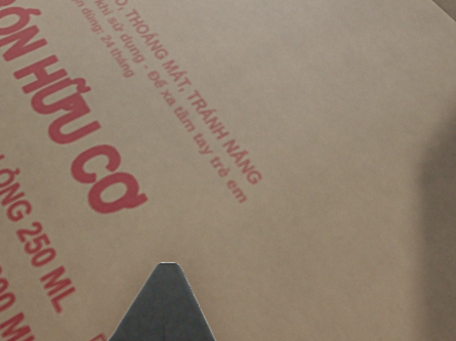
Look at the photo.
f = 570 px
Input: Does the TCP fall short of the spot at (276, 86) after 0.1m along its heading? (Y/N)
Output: N.
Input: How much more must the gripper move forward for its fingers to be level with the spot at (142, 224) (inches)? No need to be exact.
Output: ~1in.
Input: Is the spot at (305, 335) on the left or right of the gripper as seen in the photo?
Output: Right.
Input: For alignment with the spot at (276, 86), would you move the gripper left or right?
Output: Right.
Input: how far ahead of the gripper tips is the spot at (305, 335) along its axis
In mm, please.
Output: ~7mm.
